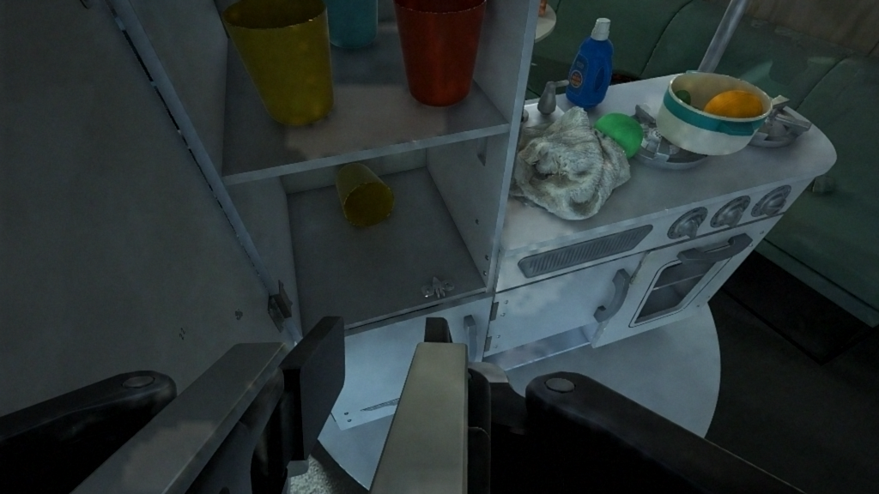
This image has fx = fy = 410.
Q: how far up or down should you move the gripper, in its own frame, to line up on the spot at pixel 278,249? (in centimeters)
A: Down by 2 cm
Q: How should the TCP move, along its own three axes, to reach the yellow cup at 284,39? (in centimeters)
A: Left by 9 cm, up by 15 cm and forward by 19 cm
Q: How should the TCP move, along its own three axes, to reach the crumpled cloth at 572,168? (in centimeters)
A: Right by 18 cm, up by 7 cm and forward by 40 cm
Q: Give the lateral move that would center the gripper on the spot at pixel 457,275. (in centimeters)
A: Right by 4 cm
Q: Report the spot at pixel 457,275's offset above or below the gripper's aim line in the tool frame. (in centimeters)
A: Down by 7 cm
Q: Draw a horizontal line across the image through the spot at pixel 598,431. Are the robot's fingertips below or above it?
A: Above
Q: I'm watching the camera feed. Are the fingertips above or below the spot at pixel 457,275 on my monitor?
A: Below
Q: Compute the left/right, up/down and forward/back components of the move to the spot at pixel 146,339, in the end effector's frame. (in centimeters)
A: Left by 13 cm, down by 3 cm and forward by 8 cm
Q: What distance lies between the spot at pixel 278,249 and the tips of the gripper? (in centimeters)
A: 39 cm
